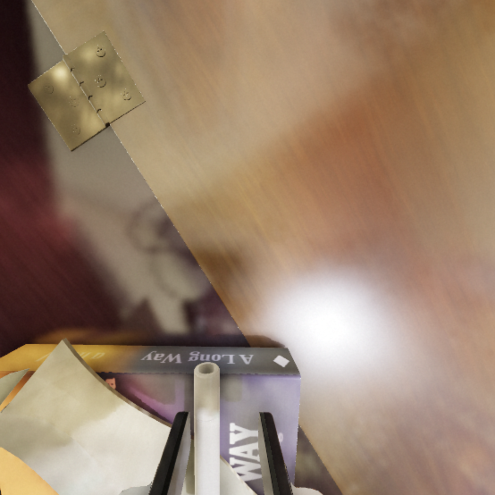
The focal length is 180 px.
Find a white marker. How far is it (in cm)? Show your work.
Location: (206, 486)
Edges: (195, 471), (219, 471)
Span in pixels = 219 − 195 = 24 px
Real span ≈ 1.3 cm
Depth = focal length × real span / span in pixels = 180 × 1.3 / 24 = 9.8 cm
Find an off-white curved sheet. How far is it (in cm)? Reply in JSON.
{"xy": [50, 421], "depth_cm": 7.8}
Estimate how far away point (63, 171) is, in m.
0.12
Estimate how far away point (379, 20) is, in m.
0.11
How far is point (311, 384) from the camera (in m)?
0.14
